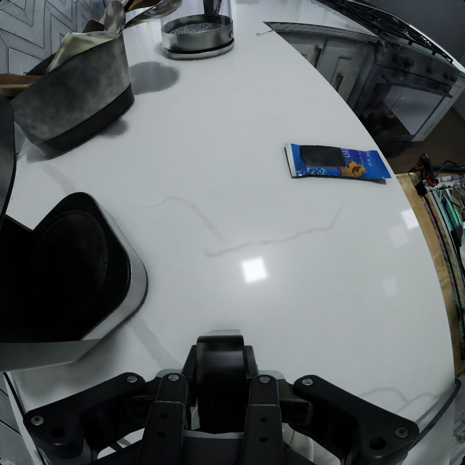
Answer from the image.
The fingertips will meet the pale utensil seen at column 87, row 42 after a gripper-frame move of 165 millimetres left, 306 millimetres up and 20 millimetres forward.
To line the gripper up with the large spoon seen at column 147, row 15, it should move 123 millimetres left and 415 millimetres up.
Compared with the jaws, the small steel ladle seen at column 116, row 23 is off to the left.
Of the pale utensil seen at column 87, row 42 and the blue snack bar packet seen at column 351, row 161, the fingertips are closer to the blue snack bar packet.
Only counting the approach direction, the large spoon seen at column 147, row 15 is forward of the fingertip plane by 70 millimetres.
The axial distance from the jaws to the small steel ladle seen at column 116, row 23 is 38 millimetres.
